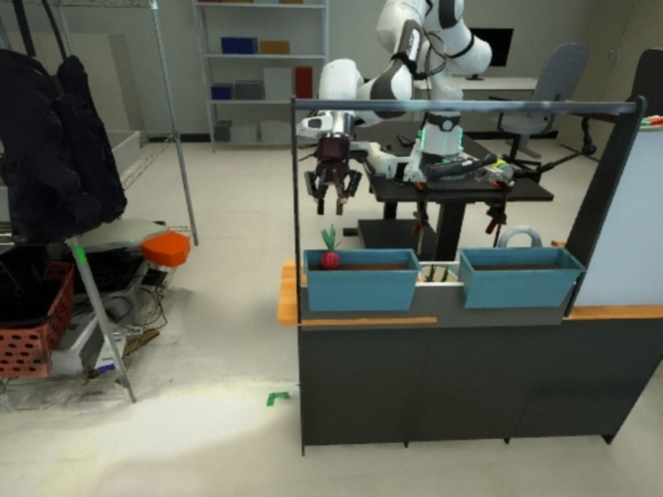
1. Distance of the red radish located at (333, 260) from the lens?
About 34.8 inches
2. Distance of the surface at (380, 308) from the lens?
About 35.9 inches
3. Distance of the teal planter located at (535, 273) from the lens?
About 34.1 inches
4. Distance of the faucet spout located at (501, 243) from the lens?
About 37.5 inches
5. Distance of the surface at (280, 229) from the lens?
About 103.4 inches
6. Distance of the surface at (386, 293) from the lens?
About 34.9 inches
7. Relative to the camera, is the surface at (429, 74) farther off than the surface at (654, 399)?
Nope
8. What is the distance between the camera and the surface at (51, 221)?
About 38.2 inches
